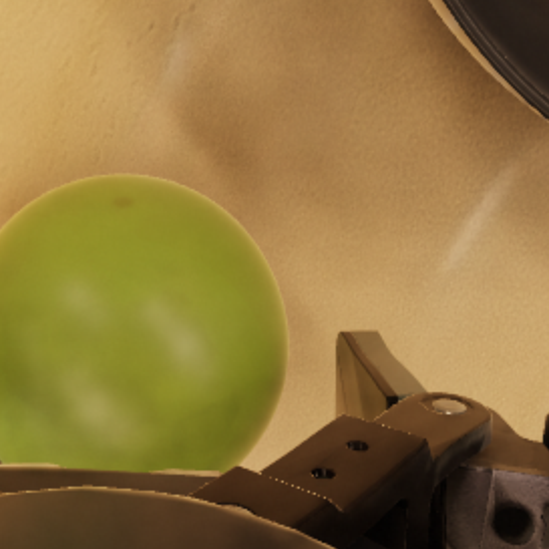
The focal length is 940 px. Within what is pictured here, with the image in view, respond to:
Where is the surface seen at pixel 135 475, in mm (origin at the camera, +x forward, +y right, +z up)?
(121, -18, -25)

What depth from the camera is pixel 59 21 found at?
0.21 meters

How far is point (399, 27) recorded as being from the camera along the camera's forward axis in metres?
0.22

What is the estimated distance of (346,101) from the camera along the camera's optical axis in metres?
0.22

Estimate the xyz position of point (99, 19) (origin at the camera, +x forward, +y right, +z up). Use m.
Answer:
(0.207, -0.040, 0.058)

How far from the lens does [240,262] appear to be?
17.7cm

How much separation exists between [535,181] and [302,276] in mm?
60

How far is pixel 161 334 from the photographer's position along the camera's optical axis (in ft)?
0.53

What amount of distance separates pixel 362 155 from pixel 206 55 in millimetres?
44

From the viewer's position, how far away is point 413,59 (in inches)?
8.71

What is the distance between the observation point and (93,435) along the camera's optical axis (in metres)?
0.16

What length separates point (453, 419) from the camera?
0.466 ft

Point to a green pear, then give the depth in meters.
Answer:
(123, 342), 0.161 meters
